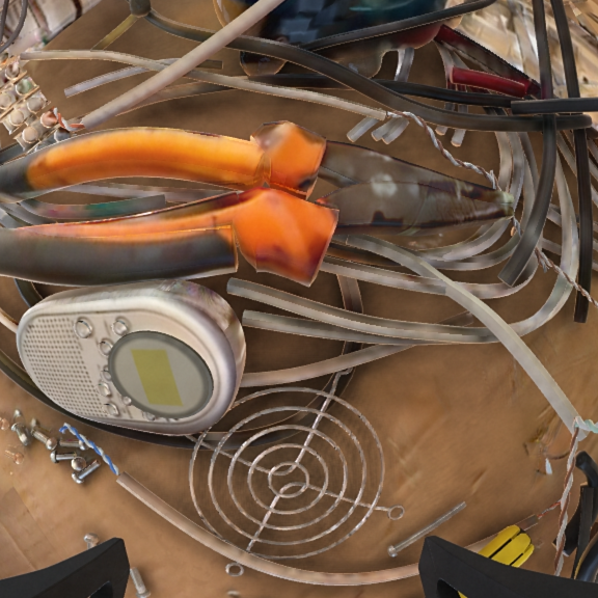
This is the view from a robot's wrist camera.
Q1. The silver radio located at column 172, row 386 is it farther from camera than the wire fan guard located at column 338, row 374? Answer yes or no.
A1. no

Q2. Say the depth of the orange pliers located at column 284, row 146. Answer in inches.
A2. Estimated at 4.6 inches.

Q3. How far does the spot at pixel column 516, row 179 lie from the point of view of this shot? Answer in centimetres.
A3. 15.1 centimetres.

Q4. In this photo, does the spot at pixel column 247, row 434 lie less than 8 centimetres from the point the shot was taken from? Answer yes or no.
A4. no

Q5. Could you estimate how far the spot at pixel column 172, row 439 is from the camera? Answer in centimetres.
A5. Looks like 14.2 centimetres.

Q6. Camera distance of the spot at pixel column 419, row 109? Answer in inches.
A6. 5.7 inches or so.

